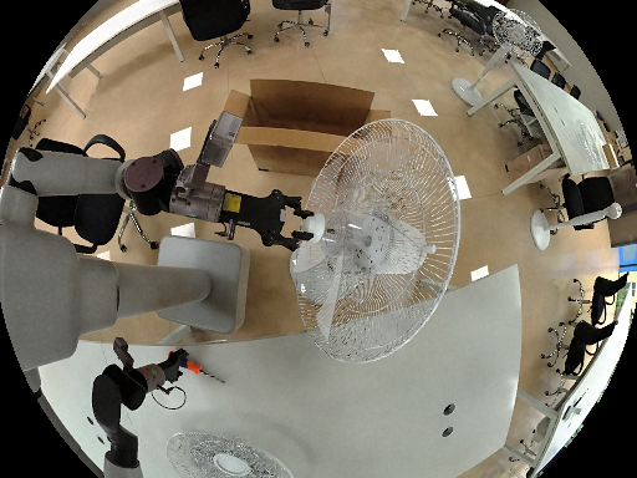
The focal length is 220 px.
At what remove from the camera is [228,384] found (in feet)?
1.671

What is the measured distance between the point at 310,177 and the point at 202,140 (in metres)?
0.883

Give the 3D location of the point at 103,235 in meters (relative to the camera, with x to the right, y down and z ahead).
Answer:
(-1.121, -0.016, 0.785)

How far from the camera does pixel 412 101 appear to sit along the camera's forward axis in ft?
5.105

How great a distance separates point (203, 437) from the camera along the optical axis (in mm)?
465

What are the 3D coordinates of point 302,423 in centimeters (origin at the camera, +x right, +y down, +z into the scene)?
(-4.6, 54.7, 50.3)

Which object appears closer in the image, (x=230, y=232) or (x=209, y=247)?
(x=230, y=232)

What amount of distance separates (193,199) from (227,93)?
175.9 cm

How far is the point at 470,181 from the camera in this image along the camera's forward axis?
4.865 ft

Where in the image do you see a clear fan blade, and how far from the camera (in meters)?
(358, 233), 0.343 meters

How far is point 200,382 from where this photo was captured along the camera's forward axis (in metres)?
0.502

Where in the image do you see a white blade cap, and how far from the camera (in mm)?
(317, 230), 356 mm

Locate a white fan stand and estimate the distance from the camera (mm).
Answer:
(304, 281), 1254 mm

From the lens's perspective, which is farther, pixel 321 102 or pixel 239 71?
pixel 239 71

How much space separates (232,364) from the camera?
520 millimetres

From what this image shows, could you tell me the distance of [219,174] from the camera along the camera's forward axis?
4.485 feet

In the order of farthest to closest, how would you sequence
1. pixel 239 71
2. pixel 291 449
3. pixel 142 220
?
pixel 239 71 → pixel 142 220 → pixel 291 449

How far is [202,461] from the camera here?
1.421ft

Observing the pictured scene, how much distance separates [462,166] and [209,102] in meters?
2.132

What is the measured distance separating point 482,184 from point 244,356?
2000 millimetres
